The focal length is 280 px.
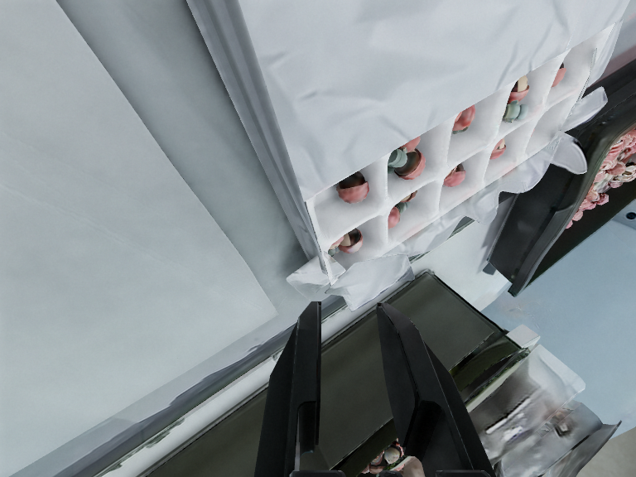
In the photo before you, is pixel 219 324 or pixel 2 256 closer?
pixel 2 256

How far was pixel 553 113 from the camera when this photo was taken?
231 millimetres

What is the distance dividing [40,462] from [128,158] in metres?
0.23

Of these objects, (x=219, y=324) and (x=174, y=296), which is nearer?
(x=174, y=296)

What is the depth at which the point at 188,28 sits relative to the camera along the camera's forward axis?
9.6 centimetres

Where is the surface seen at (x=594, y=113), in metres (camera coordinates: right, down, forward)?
(0.220, -0.100, 0.224)

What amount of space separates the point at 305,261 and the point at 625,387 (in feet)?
2.42

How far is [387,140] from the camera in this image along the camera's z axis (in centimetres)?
13.6

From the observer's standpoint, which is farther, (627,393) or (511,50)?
(627,393)

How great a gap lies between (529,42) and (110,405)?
32.9 centimetres

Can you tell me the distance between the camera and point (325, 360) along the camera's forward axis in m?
0.30

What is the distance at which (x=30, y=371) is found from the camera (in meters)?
0.14

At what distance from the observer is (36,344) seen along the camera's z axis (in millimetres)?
133

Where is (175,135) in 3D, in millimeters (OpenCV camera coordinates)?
(-57, -41, 113)

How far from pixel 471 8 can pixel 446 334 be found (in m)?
0.27

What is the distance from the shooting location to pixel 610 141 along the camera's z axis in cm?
24.3

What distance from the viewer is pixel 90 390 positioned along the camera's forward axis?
0.555 feet
